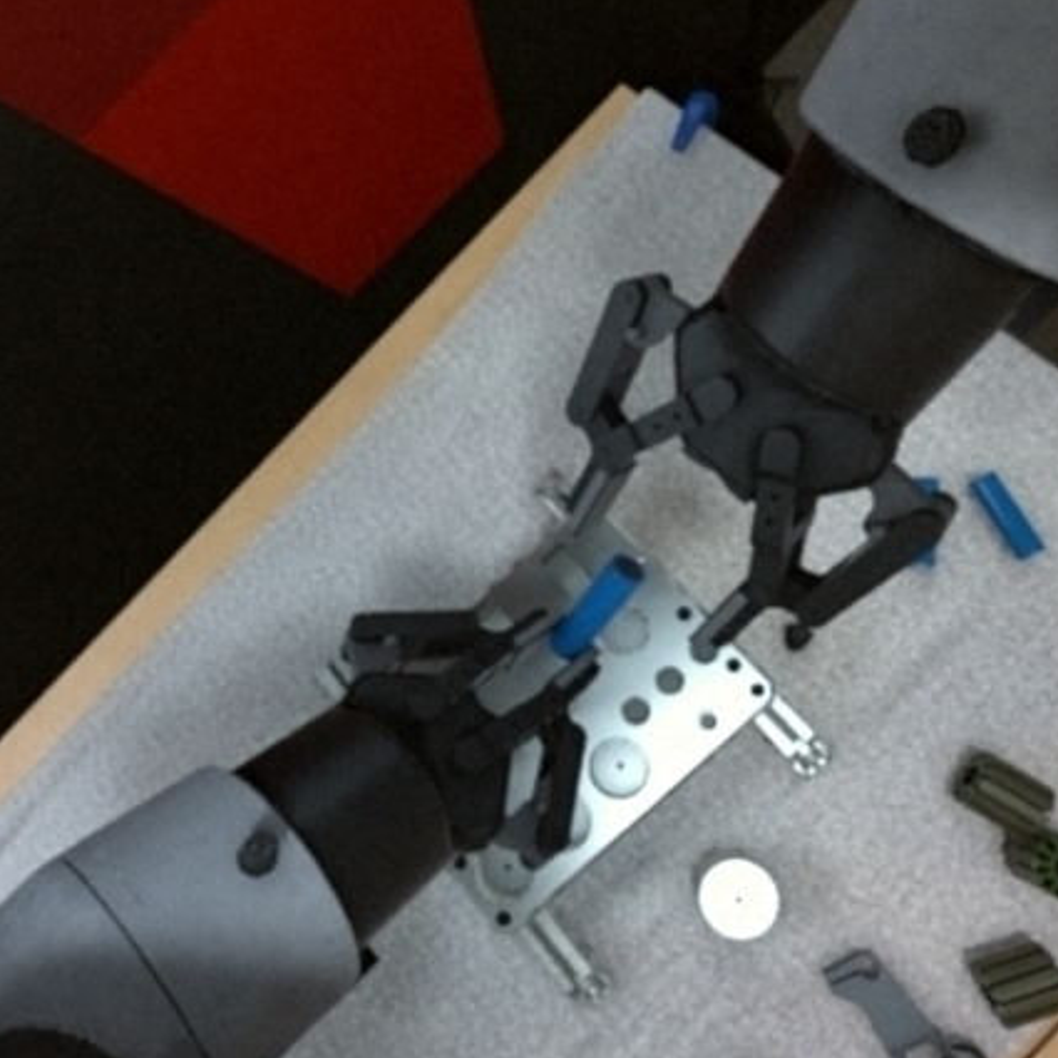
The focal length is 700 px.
[INFO] the round grey metal block at pixel x=748, y=900 est. width (millimeters): 50
[INFO] Euclidean distance the dark grey bracket at pixel x=875, y=989 to the round grey metal block at pixel x=748, y=900 (millimeters): 99
